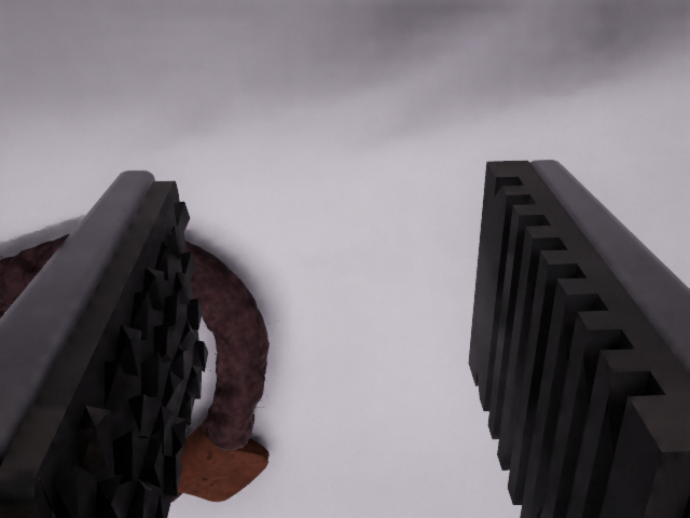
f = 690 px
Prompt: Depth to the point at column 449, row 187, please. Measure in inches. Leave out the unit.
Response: 4.7

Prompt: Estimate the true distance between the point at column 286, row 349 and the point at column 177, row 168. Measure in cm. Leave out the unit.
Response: 3.9

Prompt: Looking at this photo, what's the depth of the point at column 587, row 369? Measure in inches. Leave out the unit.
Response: 1.7

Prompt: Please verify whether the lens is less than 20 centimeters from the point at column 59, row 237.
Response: Yes.

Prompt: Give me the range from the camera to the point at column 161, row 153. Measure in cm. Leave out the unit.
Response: 11.7

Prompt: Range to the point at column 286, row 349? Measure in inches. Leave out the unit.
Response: 5.1

